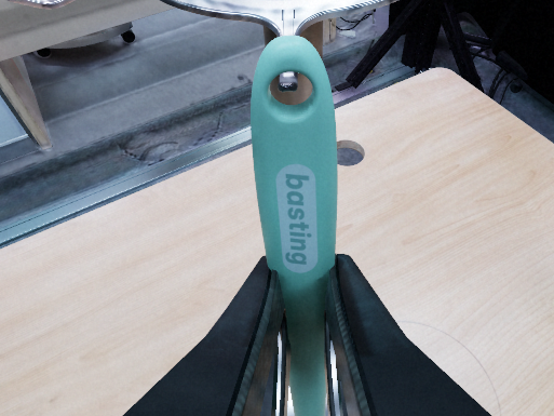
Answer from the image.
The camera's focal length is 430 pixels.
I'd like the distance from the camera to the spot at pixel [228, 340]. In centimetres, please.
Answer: 6.4 centimetres
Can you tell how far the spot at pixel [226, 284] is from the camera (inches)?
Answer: 19.0 inches
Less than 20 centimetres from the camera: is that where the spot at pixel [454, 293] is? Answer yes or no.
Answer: no
